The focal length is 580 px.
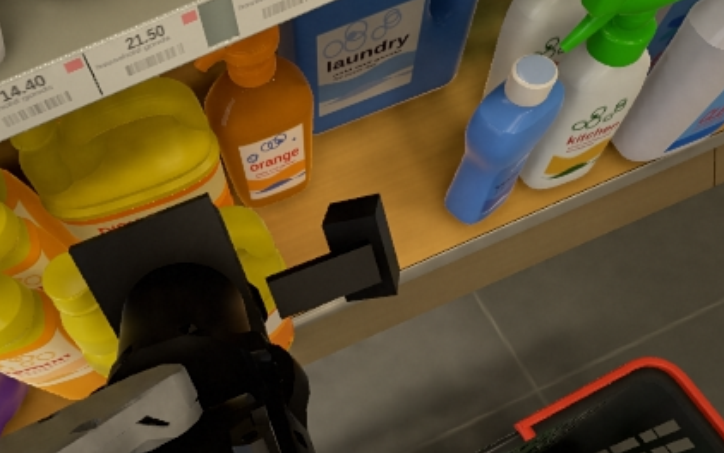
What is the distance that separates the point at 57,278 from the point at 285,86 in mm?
233

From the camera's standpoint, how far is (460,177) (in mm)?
539

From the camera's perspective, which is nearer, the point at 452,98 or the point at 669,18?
the point at 669,18

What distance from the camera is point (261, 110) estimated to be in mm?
455

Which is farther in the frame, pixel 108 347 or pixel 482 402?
pixel 482 402

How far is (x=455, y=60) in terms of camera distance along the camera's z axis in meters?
0.615

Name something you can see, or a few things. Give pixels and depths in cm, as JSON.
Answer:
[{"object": "orange pump soap bottle", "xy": [241, 117], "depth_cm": 45.2}, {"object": "small blue bottle", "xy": [518, 129], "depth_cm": 45.1}]

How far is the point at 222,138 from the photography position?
465 millimetres

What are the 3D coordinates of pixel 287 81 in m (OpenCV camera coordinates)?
(-0.060, -0.110, 0.455)

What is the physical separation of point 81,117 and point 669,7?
0.455m

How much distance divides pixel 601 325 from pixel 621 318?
0.082 feet

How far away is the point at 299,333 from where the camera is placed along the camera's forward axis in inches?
21.35

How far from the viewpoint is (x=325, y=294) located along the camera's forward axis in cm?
26.0

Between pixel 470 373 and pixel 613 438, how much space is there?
157 millimetres

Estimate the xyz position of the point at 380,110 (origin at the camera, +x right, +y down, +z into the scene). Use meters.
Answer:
(0.013, -0.118, 0.632)

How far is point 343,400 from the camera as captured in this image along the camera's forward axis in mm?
658

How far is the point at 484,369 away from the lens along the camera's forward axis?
68.8 cm

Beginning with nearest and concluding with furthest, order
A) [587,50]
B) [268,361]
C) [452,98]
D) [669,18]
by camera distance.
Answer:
[268,361] → [587,50] → [669,18] → [452,98]
